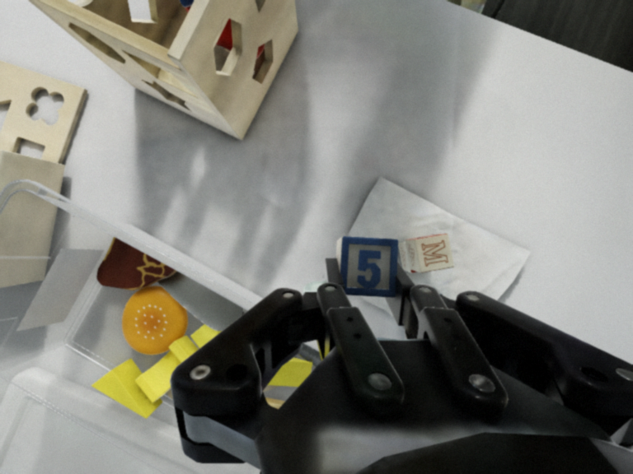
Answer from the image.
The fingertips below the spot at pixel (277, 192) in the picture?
yes
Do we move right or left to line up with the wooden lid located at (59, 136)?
left
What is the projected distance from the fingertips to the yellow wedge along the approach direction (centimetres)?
7.4 cm
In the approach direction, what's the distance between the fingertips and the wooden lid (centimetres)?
18.6 cm
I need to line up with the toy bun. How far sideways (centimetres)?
left by 19.9 cm
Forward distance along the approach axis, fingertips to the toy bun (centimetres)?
10.8 cm
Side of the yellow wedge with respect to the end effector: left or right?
left
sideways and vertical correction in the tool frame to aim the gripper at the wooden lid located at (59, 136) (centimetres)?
left by 31.1 cm, up by 8.7 cm
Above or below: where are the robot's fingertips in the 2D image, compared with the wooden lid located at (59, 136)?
below
